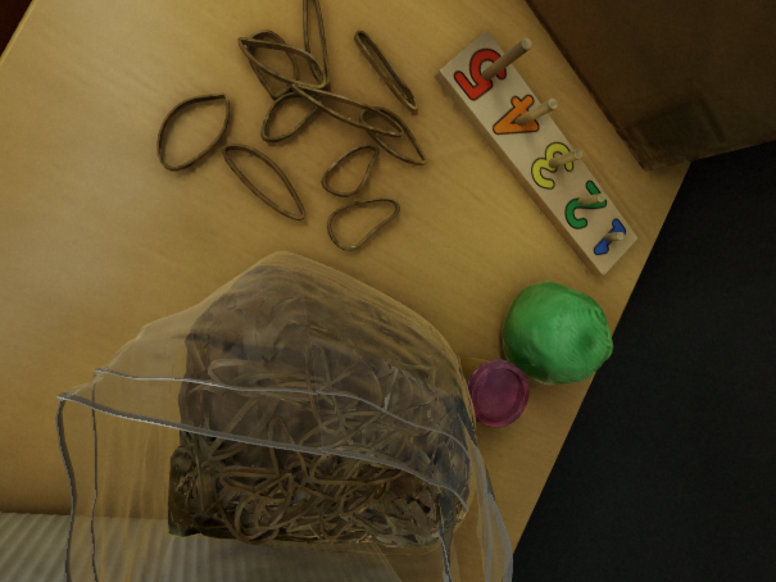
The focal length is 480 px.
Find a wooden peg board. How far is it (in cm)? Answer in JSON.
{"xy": [571, 210], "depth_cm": 39.6}
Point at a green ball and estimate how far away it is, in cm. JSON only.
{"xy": [575, 336], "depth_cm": 34.3}
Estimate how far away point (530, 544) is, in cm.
47.6
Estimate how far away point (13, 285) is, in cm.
26.9
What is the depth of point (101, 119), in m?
0.275
